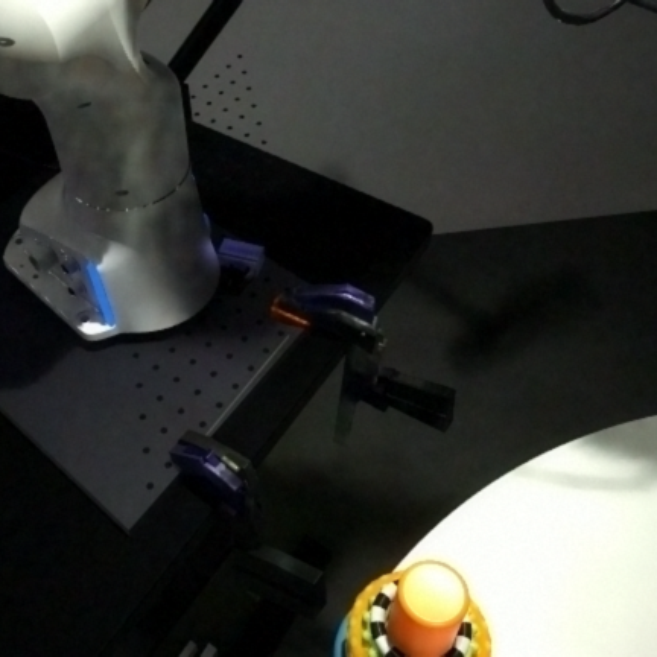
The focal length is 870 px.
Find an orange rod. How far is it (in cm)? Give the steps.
Location: (428, 598)
Opposite edges: (393, 600), (463, 619)
Apparent size = sqrt((463 - 393)^2 + (619 - 600)^2) = 73 px
True size ≈ 3.9 cm
Depth = focal length * true size / apparent size = 870 * 3.9 / 73 = 46.5 cm
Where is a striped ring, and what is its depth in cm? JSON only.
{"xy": [380, 636], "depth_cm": 51.3}
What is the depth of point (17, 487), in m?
0.752
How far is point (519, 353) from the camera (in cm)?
203.5
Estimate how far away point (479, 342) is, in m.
2.063
